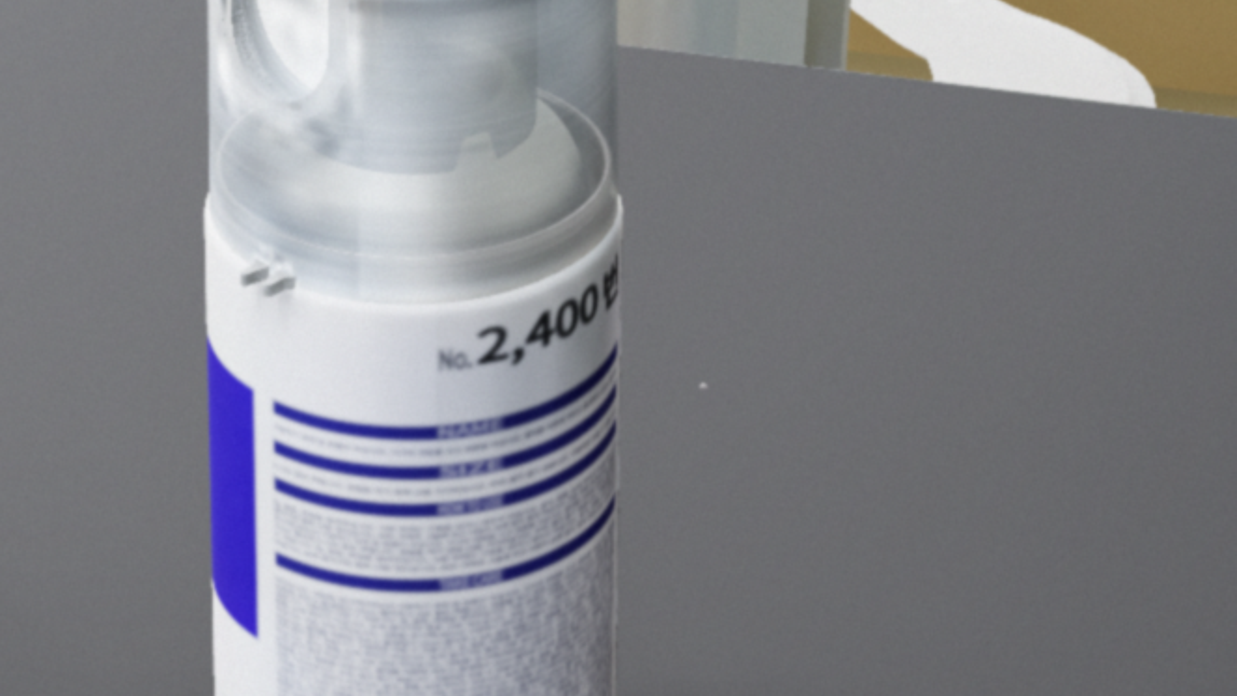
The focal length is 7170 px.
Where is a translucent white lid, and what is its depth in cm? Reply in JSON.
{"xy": [396, 174], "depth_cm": 100.0}
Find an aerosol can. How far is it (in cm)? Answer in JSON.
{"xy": [418, 474], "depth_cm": 102.5}
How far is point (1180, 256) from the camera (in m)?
1.344
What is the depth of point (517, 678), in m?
1.048
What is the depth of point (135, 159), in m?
1.381
